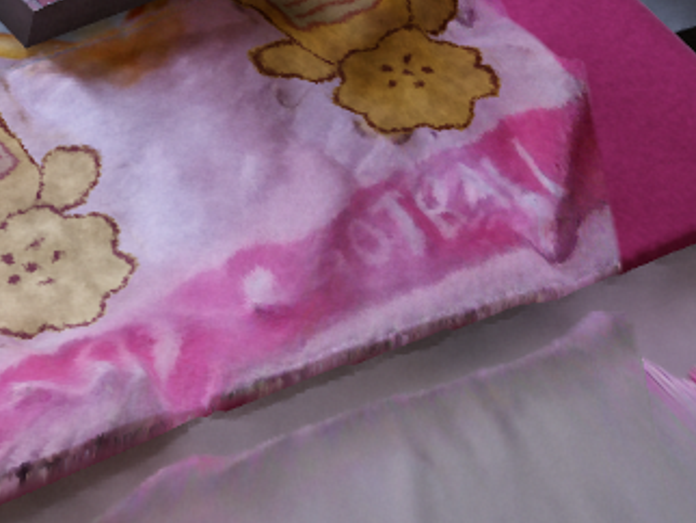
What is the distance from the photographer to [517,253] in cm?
231.7

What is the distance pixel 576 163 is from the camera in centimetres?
240.5

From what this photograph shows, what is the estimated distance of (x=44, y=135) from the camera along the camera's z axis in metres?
2.263

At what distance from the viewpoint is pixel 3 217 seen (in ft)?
7.226

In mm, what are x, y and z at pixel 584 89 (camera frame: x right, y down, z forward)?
(185, -134, 2469)

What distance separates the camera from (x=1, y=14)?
2.326 m

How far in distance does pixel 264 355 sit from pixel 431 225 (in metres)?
0.208

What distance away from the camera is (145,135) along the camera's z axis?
7.520ft

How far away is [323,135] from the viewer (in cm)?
235.7

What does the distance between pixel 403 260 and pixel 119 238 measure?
20.8 cm

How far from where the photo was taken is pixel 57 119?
2.282 meters

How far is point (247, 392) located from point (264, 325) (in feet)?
0.214

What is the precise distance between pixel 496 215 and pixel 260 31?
0.773 ft

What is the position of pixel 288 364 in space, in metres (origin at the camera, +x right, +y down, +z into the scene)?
(-0.041, 0.071, 2.175)

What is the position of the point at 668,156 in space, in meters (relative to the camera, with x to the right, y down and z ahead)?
(0.247, -0.081, 2.443)

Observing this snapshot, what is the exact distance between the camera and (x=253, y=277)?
2.222 metres
